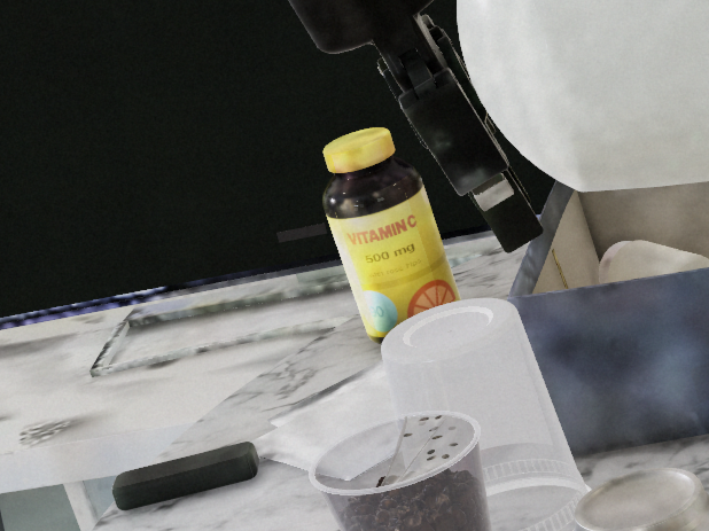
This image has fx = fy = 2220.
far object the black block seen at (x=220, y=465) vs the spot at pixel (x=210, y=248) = the spot at pixel (x=210, y=248)
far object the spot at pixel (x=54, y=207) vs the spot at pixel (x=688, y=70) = the spot at pixel (x=54, y=207)
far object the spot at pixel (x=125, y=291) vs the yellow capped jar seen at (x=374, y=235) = the spot at pixel (x=125, y=291)
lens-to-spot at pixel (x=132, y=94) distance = 7.5 feet
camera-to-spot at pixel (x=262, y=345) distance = 7.4 feet
